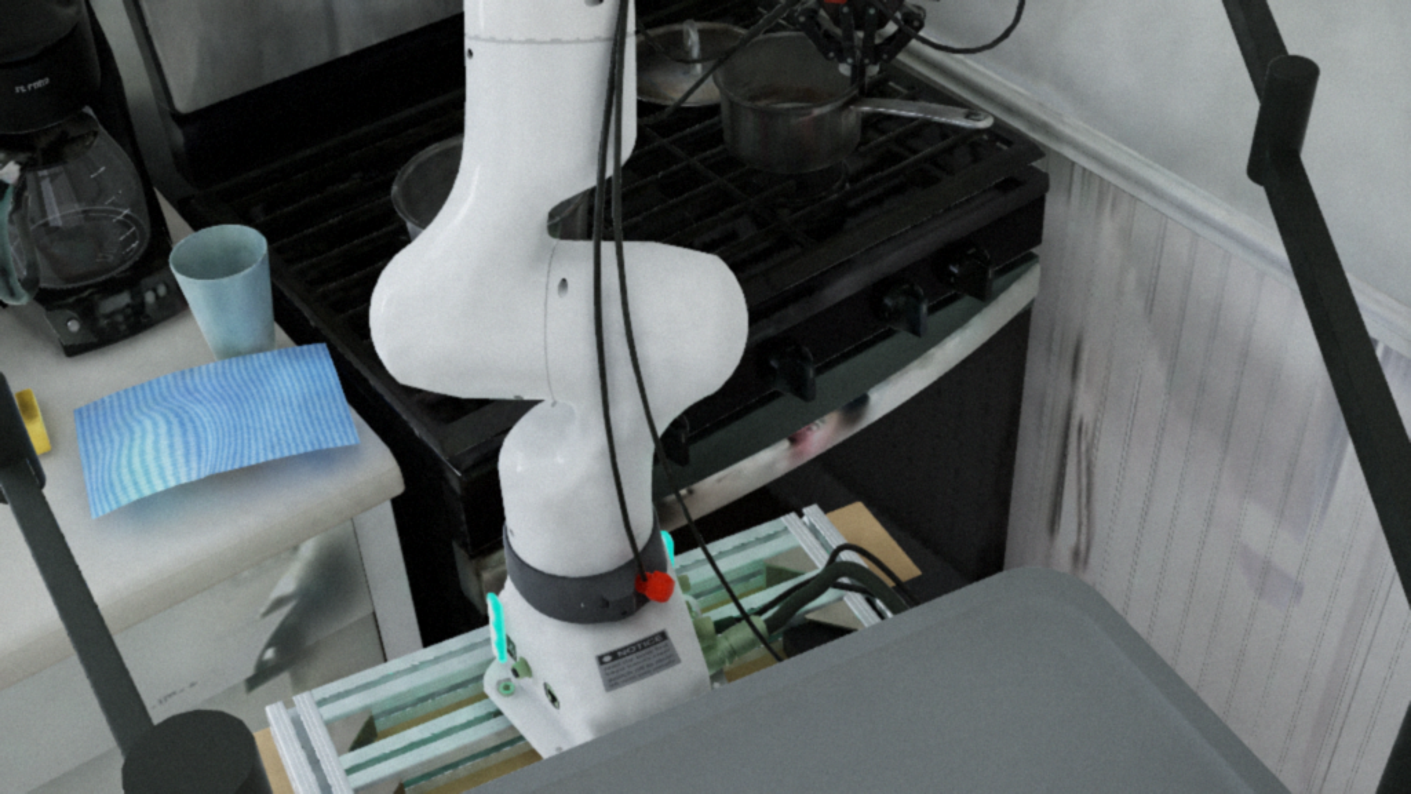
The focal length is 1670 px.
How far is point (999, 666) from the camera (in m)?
1.12
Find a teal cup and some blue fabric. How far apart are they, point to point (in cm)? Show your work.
Teal cup: pixel (243, 294), depth ≈ 153.4 cm
Blue fabric: pixel (307, 408), depth ≈ 151.5 cm
Offset in the image plane ≈ 12.3 cm
Depth offset = 153.4 − 151.5 = 1.9 cm
Total distance = √(offset in the image plane² + depth offset²) = √(12.3² + 1.9²) = 12.4 cm
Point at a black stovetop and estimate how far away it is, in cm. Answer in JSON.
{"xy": [883, 226], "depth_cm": 170.3}
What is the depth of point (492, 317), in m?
1.09
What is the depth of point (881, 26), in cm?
163.3
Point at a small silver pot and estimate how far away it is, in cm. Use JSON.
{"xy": [775, 98], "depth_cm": 179.3}
